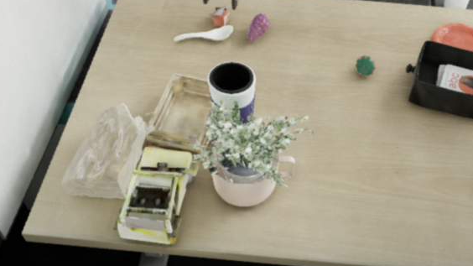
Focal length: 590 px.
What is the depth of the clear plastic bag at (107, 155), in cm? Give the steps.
Physical size ≈ 17.7 cm
Endpoints: (89, 196), (128, 109)
Size in the image = sqrt((128 - 89)^2 + (196 - 109)^2) = 95 px
Depth = focal length * physical size / size in the image = 590 * 17.7 / 95 = 109.9 cm
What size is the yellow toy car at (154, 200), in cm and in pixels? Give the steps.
Physical size ≈ 18.0 cm
Endpoints: (143, 240), (170, 150)
Size in the image = sqrt((170 - 143)^2 + (240 - 150)^2) = 94 px
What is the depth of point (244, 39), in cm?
139.0
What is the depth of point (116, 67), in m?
1.318
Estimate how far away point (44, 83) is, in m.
1.272
